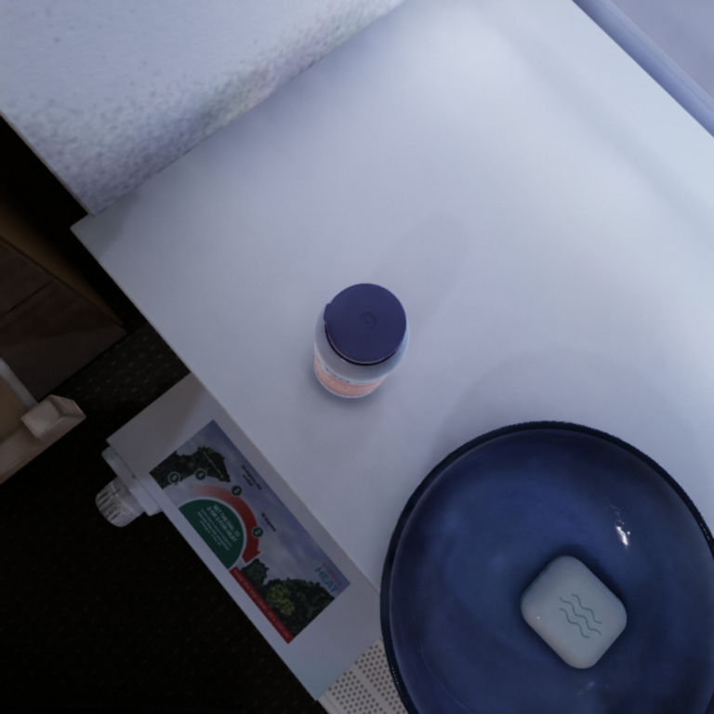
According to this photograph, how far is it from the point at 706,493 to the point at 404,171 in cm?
30.7

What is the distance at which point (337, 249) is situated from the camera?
0.365 metres

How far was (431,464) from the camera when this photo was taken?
0.341 metres

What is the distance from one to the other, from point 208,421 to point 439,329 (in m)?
0.255

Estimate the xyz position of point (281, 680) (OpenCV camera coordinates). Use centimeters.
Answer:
(-14.6, 62.6, 100.1)

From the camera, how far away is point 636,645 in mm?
304

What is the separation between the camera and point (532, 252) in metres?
0.378

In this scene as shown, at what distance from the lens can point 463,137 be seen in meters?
0.392

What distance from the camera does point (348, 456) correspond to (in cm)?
33.8

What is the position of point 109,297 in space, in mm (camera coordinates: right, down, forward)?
(-537, -128, 1123)

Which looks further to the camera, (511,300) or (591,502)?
(511,300)

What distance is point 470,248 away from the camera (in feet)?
1.228

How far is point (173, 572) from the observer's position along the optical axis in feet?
3.363

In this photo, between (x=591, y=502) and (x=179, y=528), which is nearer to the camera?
(x=591, y=502)

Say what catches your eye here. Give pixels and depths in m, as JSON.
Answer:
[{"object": "small rounded block", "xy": [579, 638], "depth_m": 0.299}]

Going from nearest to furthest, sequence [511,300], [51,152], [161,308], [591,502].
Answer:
[51,152]
[591,502]
[161,308]
[511,300]

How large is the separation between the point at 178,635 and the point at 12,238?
77.4cm

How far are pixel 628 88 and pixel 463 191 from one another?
6.64 inches
